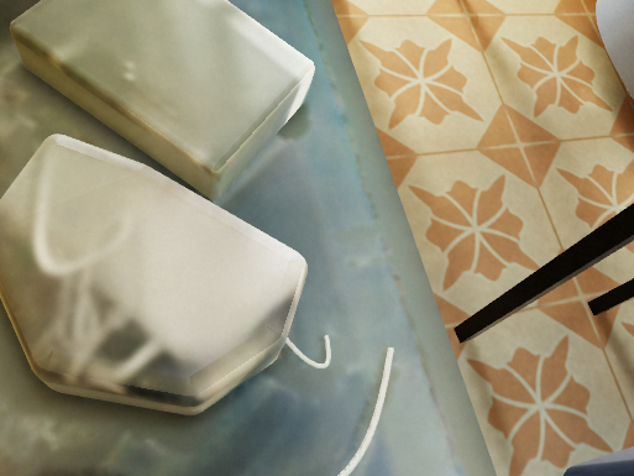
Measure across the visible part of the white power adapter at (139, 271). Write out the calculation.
True size ≈ 13.6 cm
Edge pixels: (70, 394), (187, 189)
Size in the image = √((187 - 70)² + (394 - 189)²) = 236 px
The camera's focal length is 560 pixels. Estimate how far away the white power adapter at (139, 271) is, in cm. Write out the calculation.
Distance from the camera = focal length × true size / size in the image = 560 × 13.6 / 236 = 32.3 cm
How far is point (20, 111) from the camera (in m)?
0.379
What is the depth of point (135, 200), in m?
0.330
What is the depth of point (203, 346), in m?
0.311
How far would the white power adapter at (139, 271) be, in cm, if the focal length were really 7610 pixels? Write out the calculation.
Distance from the camera = focal length × true size / size in the image = 7610 × 13.6 / 236 = 438.5 cm
